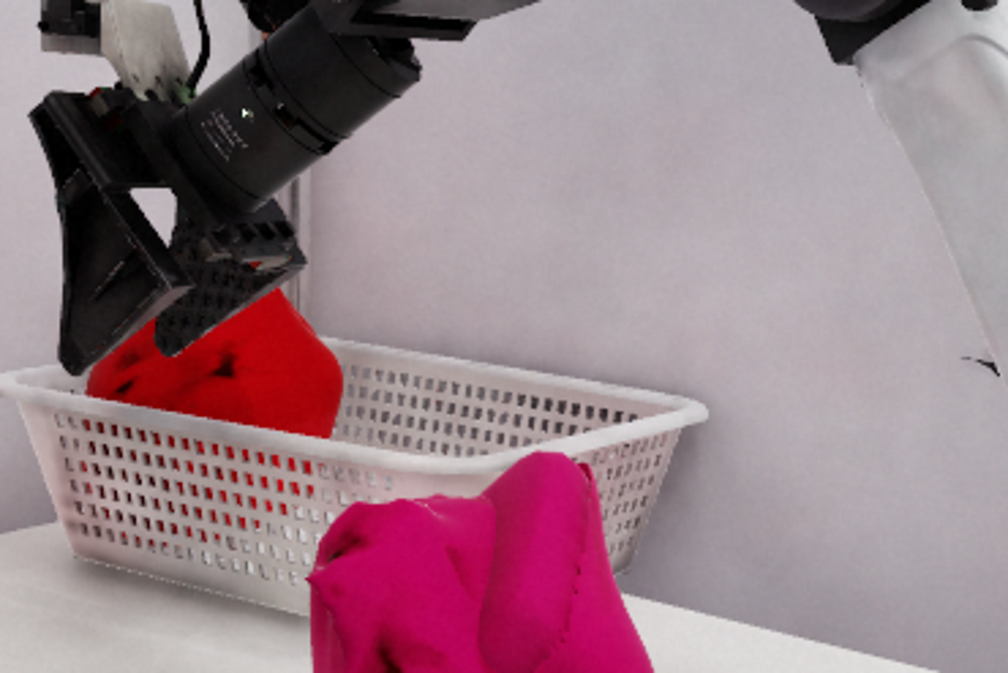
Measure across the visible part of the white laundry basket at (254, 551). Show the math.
True size: about 35.5 cm
Edges: (54, 502), (677, 441)
Size in pixels = sqrt((677 - 54)^2 + (502 - 441)^2) = 626 px
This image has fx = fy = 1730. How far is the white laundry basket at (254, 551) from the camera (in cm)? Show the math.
Depth = focal length * true size / size in pixels = 1730 * 35.5 / 626 = 98.1 cm
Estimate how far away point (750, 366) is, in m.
1.037
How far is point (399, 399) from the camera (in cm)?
118.9
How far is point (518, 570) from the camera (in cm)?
53.0
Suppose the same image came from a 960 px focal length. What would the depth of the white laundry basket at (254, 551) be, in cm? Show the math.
Depth = focal length * true size / size in pixels = 960 * 35.5 / 626 = 54.4 cm
